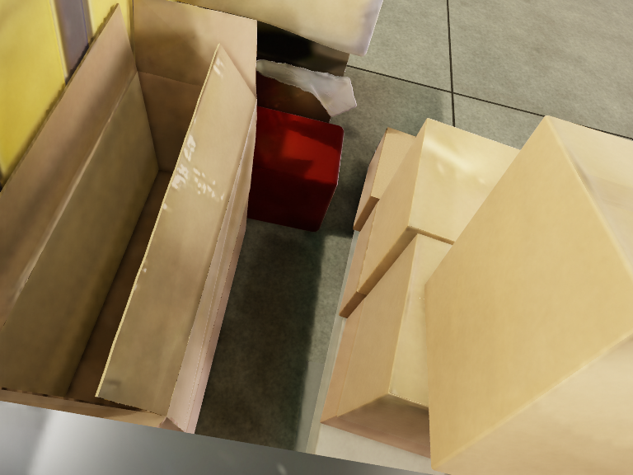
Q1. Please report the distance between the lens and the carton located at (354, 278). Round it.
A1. About 114 centimetres.

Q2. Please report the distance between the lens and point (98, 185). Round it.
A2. About 84 centimetres.

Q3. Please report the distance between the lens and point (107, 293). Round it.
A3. About 101 centimetres.

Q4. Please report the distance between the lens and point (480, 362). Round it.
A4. About 46 centimetres.

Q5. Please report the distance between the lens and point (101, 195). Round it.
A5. About 86 centimetres.

